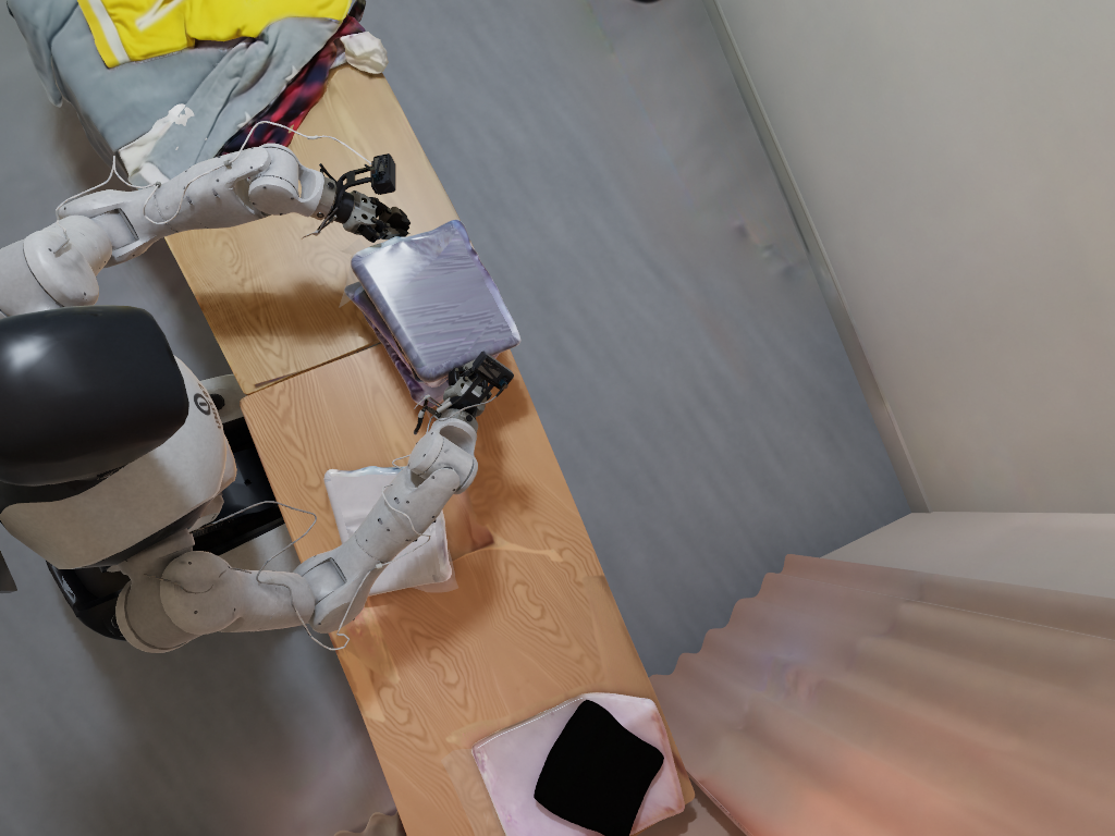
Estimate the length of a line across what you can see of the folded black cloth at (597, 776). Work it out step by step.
Real size ≈ 21.4 cm
Edges: (575, 823), (621, 725)
Size in the image = √((621 − 575)² + (823 − 725)²) = 108 px
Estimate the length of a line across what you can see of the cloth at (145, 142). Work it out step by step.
Real size ≈ 19.8 cm
Edges: (121, 166), (185, 105)
Size in the image = √((185 − 121)² + (166 − 105)²) = 88 px
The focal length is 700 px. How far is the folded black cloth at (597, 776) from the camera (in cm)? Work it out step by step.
Depth = focal length × real size / size in the image = 700 × 21.4 / 108 = 138.7 cm
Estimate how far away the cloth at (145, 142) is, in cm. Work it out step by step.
Depth = focal length × real size / size in the image = 700 × 19.8 / 88 = 157.5 cm
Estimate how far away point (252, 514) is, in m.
1.914
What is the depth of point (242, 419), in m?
1.858
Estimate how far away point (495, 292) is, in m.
1.373
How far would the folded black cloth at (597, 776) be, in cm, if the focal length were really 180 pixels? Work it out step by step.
Depth = focal length × real size / size in the image = 180 × 21.4 / 108 = 35.7 cm
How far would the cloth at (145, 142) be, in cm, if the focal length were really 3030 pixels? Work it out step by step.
Depth = focal length × real size / size in the image = 3030 × 19.8 / 88 = 681.8 cm
